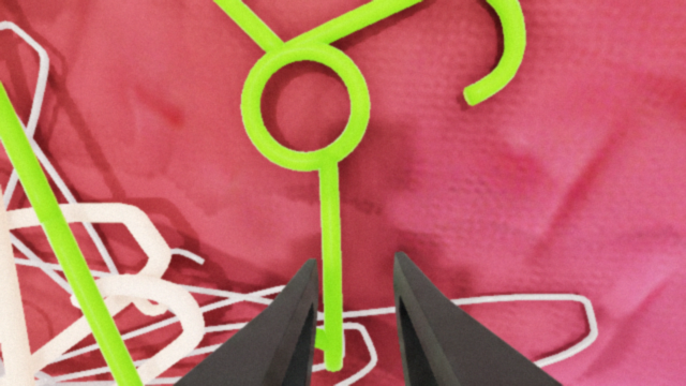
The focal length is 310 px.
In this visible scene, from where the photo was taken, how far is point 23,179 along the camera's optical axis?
0.123 m

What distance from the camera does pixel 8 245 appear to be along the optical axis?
144 millimetres

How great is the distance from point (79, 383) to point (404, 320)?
0.666 feet

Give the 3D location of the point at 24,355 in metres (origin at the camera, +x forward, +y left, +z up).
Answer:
(0.147, 0.150, -0.076)

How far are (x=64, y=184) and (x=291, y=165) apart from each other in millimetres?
135

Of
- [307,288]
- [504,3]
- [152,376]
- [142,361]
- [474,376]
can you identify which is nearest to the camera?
[474,376]

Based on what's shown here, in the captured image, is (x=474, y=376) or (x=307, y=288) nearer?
(x=474, y=376)

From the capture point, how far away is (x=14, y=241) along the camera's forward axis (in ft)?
0.575

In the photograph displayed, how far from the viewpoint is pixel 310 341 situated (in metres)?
0.097

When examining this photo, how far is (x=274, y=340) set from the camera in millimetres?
64

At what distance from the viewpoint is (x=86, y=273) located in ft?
0.419

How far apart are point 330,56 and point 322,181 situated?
0.159ft

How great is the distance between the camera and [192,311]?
0.441 ft

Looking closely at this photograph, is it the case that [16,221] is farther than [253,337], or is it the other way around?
[16,221]

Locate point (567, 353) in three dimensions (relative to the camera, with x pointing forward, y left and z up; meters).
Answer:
(0.151, -0.109, -0.078)

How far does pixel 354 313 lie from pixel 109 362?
105 mm

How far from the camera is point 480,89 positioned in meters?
0.120
